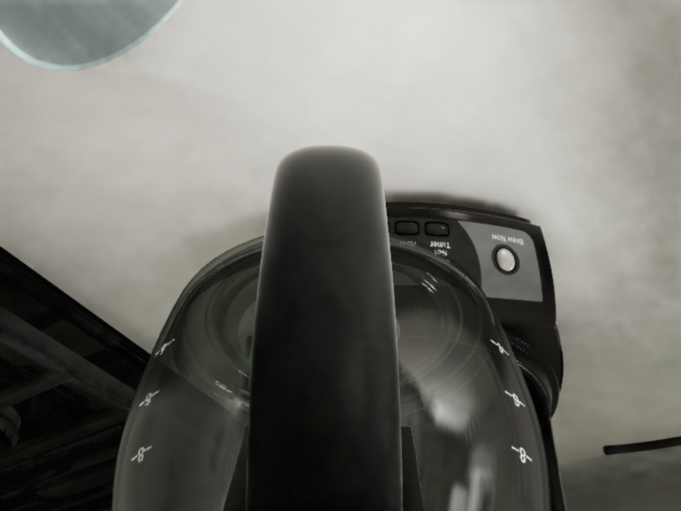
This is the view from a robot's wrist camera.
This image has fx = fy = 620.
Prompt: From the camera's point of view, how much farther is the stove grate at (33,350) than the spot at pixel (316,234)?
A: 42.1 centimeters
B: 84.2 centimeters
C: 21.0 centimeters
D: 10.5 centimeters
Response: C: 21.0 centimeters

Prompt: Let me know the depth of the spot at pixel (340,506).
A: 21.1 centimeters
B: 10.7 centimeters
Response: B: 10.7 centimeters

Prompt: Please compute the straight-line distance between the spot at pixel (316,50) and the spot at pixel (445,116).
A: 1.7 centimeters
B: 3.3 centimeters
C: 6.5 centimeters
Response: C: 6.5 centimeters

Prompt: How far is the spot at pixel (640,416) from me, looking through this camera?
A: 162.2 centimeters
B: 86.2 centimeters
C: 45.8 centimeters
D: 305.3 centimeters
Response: C: 45.8 centimeters

